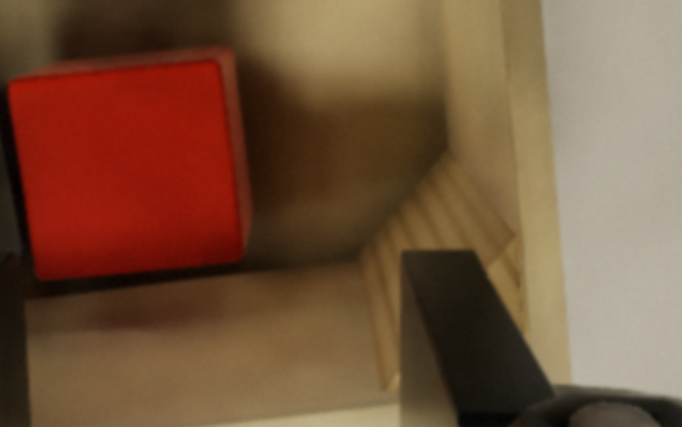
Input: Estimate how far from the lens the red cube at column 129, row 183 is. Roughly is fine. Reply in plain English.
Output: Depth: 15 cm.
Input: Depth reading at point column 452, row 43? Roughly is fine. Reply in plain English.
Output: About 16 cm.
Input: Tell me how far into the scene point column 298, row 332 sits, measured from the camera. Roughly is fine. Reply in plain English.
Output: Approximately 15 cm.
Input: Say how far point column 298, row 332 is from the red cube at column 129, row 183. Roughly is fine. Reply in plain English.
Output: Looks like 3 cm.
